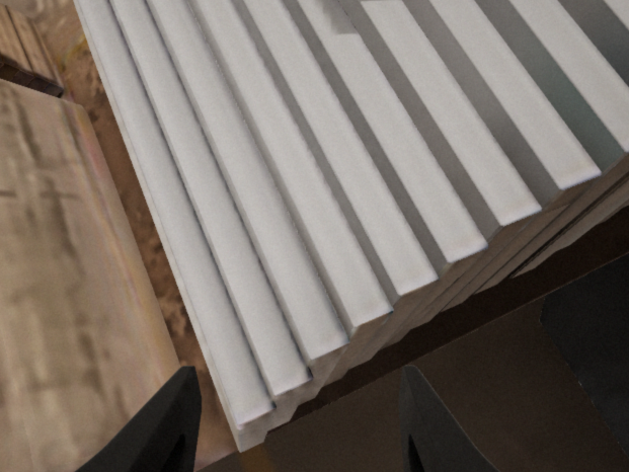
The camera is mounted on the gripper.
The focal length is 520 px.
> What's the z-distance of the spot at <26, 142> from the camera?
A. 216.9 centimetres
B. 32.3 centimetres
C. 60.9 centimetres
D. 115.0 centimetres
B. 32.3 centimetres
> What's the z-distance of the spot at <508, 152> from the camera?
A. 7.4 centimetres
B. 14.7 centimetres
B. 14.7 centimetres
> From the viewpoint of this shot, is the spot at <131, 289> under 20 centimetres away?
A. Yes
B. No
B. No
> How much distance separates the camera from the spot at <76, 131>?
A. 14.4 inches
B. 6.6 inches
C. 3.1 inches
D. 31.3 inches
A. 14.4 inches
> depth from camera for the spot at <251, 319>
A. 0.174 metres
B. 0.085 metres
A. 0.174 metres
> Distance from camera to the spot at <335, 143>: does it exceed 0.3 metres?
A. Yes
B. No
B. No
